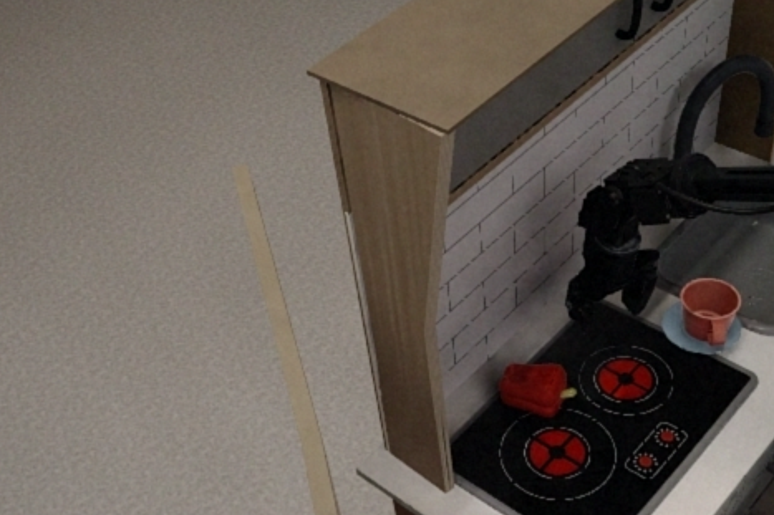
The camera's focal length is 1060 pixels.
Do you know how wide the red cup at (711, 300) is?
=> approximately 2.1 in
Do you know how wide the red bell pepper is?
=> approximately 1.9 in
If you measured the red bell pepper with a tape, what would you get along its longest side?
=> approximately 2.9 in
